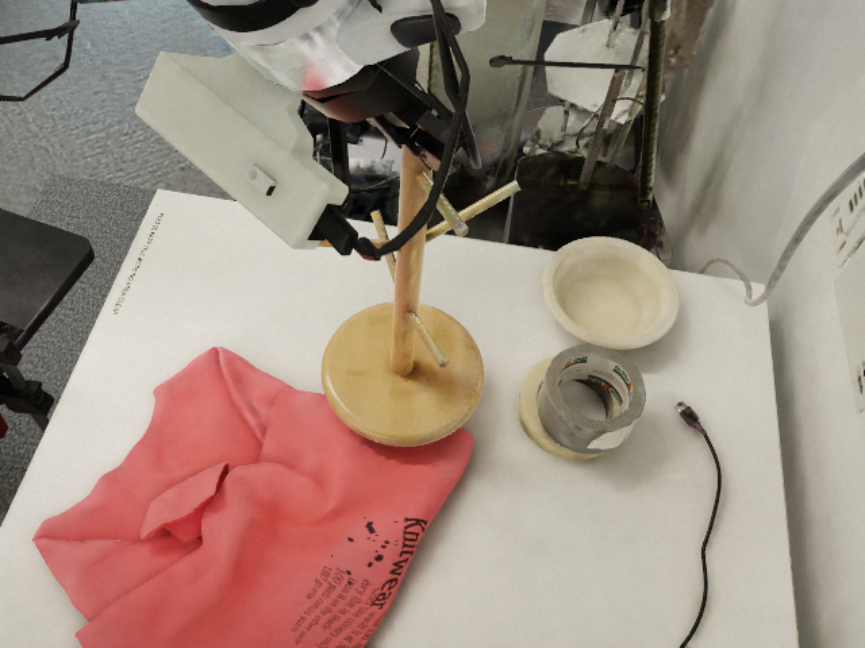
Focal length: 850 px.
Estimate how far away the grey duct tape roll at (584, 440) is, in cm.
88.1
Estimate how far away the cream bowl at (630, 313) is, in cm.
95.9
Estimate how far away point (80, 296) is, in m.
1.85
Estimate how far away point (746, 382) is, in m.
0.95
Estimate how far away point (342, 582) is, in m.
0.77
